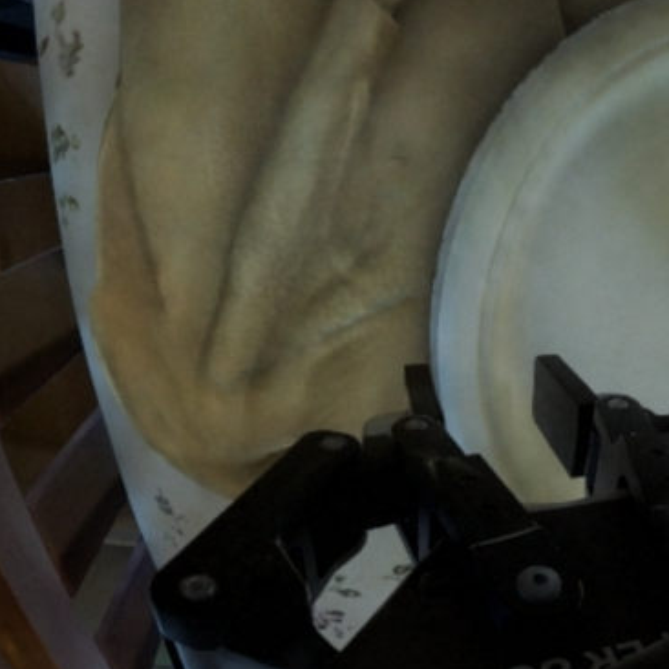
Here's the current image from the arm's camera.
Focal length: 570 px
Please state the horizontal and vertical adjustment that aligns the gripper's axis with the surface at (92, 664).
In the tool frame, pointing the fingers straight at the surface at (92, 664) calls for a shift of 6.9 in left and 6.9 in down.
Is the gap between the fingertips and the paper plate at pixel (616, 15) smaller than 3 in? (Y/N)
N.
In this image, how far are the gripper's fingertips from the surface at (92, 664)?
The fingertips are 9.8 in from the surface at (92, 664).
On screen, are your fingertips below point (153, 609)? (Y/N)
N.
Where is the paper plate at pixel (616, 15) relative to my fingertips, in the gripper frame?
The fingertips will meet the paper plate at pixel (616, 15) after a gripper-frame move of 2.0 in right, 4.7 in up and 0.8 in forward.
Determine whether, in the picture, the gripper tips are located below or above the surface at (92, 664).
The gripper tips appear above the surface at (92, 664) in the picture.
